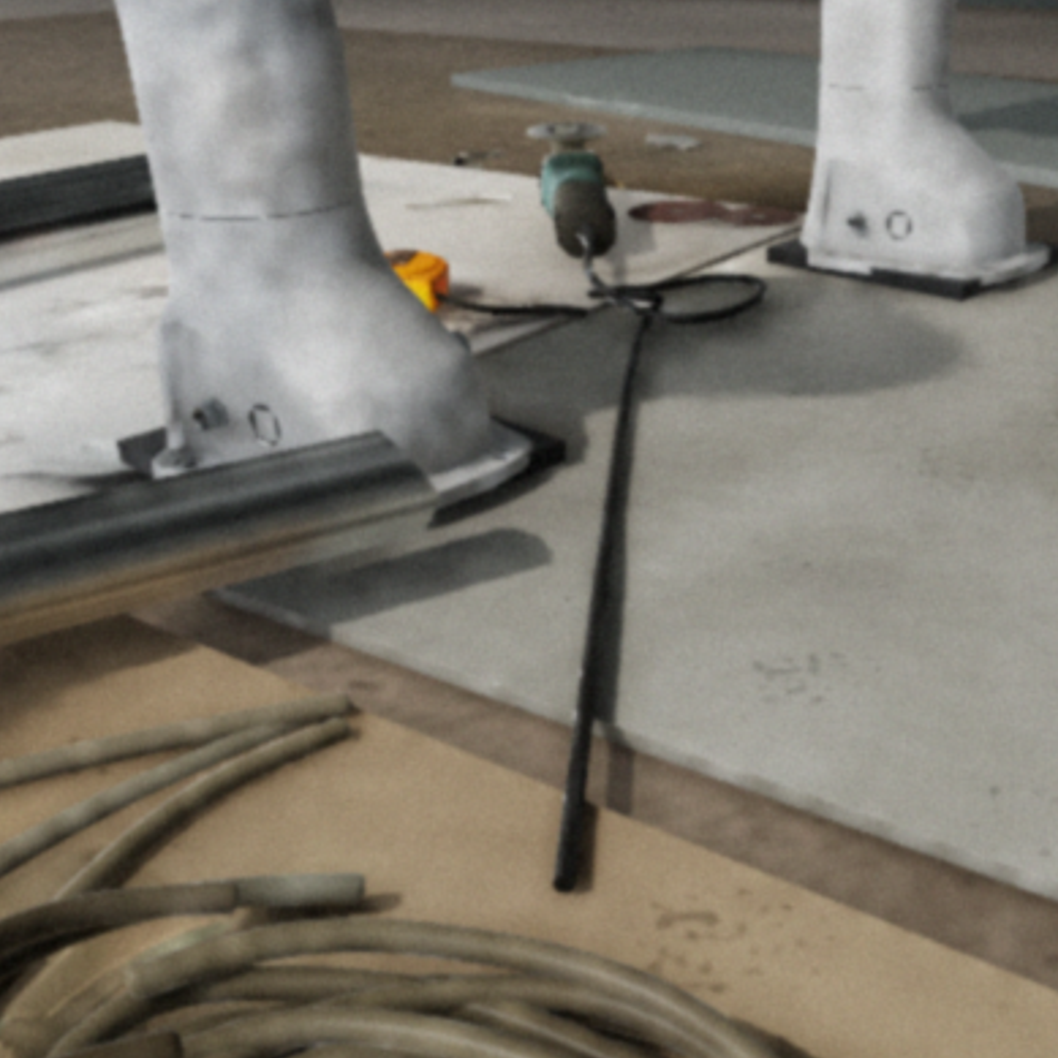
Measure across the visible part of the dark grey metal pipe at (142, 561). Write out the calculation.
True size ≈ 5.1 cm
Edge pixels: (122, 487), (153, 603)
Apparent size = √((153 − 122)² + (603 − 487)²) = 120 px
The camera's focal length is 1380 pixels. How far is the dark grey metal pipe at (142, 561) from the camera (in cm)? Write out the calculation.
Depth = focal length × true size ÷ apparent size = 1380 × 5.1 ÷ 120 = 58.6 cm
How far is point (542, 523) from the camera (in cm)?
74.6
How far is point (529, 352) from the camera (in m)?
1.011
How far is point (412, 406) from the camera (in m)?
0.737
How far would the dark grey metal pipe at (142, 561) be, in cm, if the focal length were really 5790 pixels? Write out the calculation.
Depth = focal length × true size ÷ apparent size = 5790 × 5.1 ÷ 120 = 246.1 cm
